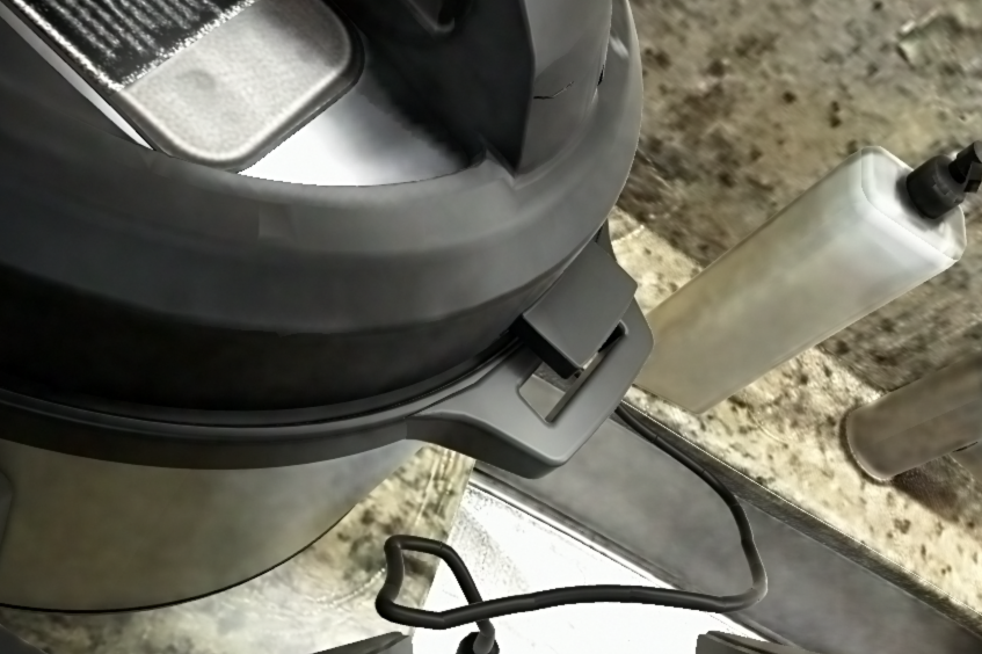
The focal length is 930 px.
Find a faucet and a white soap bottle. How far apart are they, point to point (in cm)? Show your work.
Faucet: pixel (947, 408), depth ≈ 54.5 cm
White soap bottle: pixel (877, 224), depth ≈ 39.1 cm
Offset across the image ≈ 12.4 cm
Depth offset = 54.5 - 39.1 = 15.4 cm
Distance = √(offset across the image² + depth offset²) = √(12.4² + 15.4²) = 19.8 cm
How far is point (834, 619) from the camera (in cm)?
66.5
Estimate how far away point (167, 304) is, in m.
0.151
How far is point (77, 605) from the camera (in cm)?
28.7
